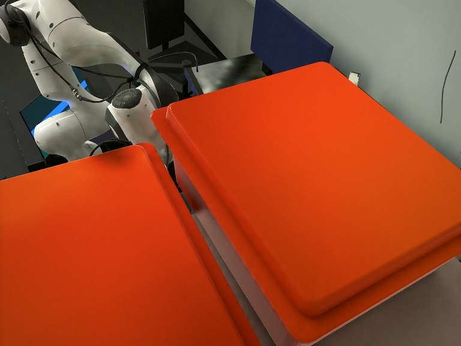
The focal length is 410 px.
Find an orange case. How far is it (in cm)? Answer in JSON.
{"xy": [359, 213], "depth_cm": 53.7}
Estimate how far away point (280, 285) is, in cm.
48.6
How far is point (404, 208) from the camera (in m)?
0.55
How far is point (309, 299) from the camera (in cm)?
45.2
